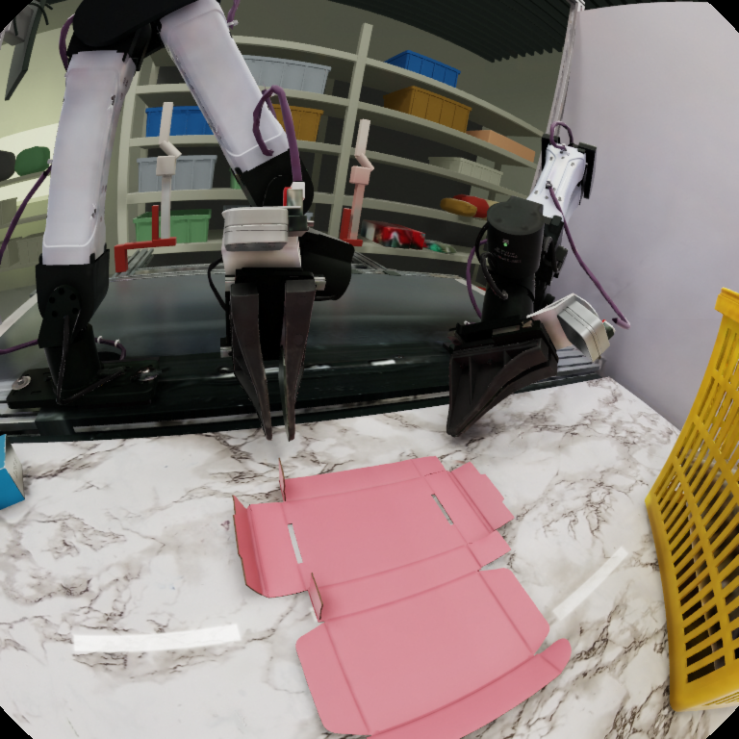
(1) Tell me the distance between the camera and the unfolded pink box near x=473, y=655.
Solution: 15.5 centimeters
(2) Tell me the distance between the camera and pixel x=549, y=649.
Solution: 15.1 centimeters
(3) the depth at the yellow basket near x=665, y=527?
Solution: 22.0 centimeters
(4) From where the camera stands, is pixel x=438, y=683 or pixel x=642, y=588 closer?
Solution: Pixel x=438, y=683
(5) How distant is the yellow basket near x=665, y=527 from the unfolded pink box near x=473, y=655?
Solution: 23.2 centimeters
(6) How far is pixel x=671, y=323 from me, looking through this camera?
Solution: 47.4 centimeters
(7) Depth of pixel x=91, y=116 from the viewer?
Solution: 16.4 centimeters
